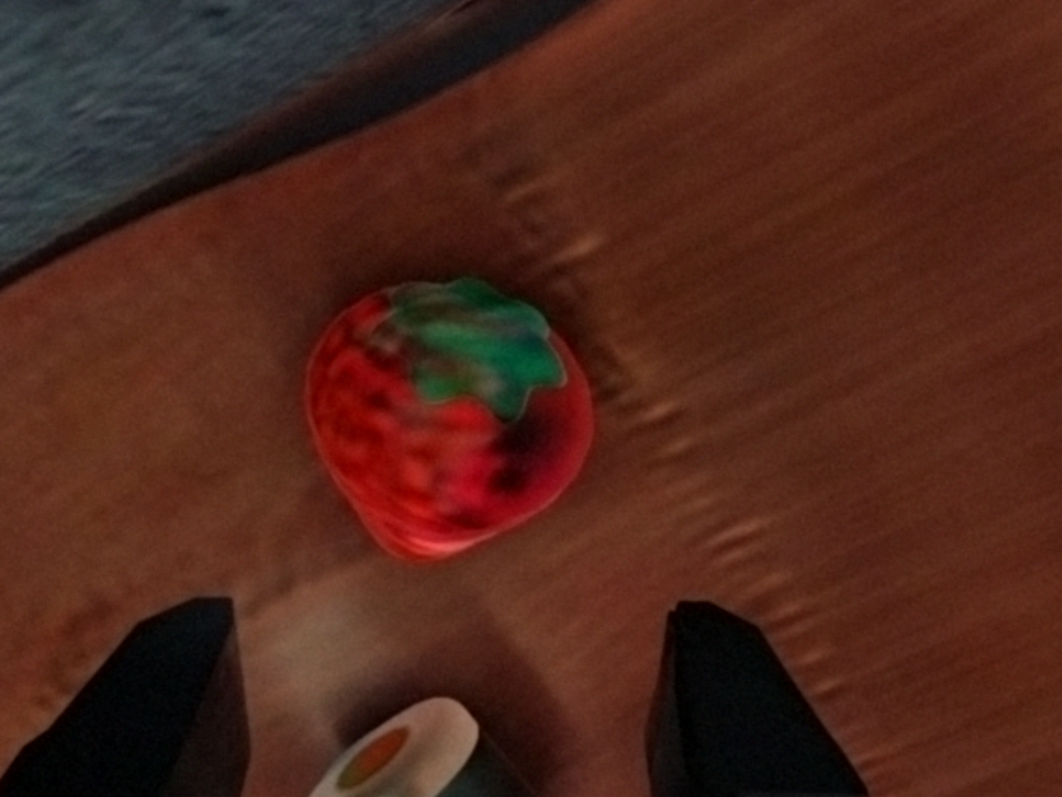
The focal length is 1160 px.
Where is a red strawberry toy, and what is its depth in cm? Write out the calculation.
Position in the image: (437, 400)
Opposite edges: (380, 290), (515, 525)
Span in pixels = sqrt((515 - 380)^2 + (525 - 290)^2) = 271 px
True span ≈ 4.1 cm
Depth = focal length * true span / span in pixels = 1160 * 4.1 / 271 = 17.5 cm
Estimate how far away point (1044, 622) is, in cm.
20.4
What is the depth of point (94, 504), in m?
0.210
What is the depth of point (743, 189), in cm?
18.8
